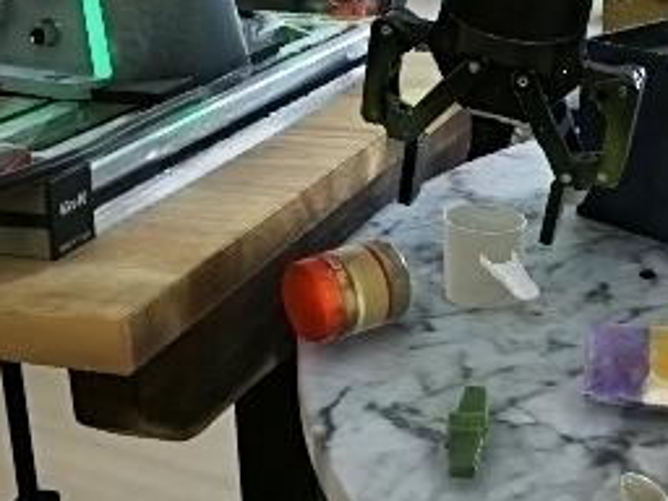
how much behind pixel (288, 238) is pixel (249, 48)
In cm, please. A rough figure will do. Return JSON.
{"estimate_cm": 17}

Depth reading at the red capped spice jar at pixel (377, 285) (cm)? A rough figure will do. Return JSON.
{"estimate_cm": 66}

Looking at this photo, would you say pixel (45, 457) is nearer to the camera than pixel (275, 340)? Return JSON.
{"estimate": false}

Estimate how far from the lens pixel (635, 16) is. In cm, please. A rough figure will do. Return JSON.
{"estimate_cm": 242}

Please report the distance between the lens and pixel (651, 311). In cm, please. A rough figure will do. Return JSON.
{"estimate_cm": 69}

